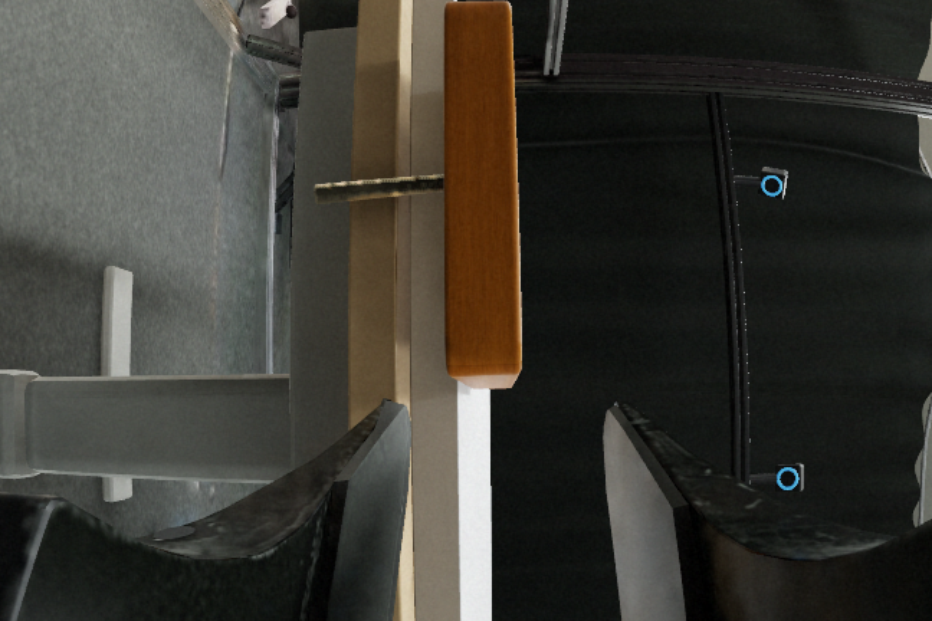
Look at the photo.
### Point (355,329), left of the hand or right of it?
Left

### The gripper needs to line up with point (72,408); what side-to-side move does that take? (in centimeters)
21.3 cm to the left

### How far off is point (383,101) from the hand's fingertips? (in centimeters)
About 14.3 cm

### depth from camera for point (355,329)
(in centimeters)
About 22.9 cm

